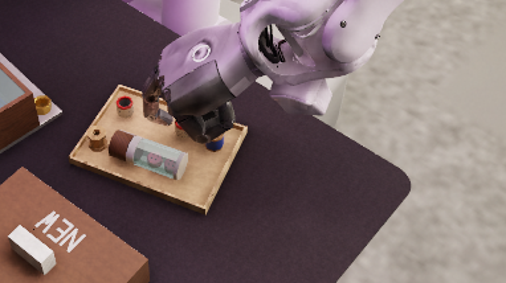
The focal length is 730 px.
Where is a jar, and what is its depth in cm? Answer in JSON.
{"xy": [172, 161], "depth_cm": 78.9}
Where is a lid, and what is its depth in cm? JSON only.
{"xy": [29, 250], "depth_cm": 68.5}
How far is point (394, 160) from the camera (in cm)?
172.2
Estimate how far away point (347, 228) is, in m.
0.760
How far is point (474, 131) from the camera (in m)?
1.774
